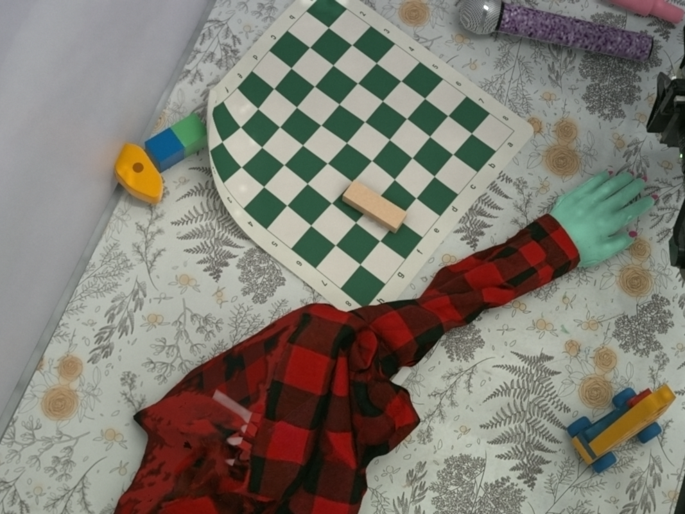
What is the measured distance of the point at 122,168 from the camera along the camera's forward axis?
4.978 ft

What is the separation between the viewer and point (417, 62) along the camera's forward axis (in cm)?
163.9

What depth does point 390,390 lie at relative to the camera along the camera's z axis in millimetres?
1414

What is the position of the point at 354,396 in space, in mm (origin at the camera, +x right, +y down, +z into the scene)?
(12, 146, 1375)

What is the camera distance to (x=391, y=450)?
1385mm

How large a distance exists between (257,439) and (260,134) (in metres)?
0.416

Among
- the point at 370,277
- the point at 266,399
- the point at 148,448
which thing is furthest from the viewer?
the point at 370,277

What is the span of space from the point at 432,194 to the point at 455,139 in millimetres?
81

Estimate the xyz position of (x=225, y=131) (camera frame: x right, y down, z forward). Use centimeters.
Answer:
(-13.9, -14.8, 155.3)

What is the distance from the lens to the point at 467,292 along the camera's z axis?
58.21 inches

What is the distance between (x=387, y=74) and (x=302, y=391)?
47.8 cm

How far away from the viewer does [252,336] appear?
139.6 centimetres

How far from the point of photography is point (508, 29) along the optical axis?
163.6cm

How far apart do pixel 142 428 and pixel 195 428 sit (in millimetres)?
99

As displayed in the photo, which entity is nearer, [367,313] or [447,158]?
[367,313]

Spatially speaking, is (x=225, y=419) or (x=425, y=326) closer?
(x=225, y=419)

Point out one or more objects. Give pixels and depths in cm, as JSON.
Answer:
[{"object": "small tan wooden block", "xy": [383, 214], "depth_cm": 154.2}, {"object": "colourful toy block vehicle", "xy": [599, 435], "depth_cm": 139.6}, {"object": "purple glitter microphone", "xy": [526, 24], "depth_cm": 162.9}]

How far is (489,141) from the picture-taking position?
1.606m
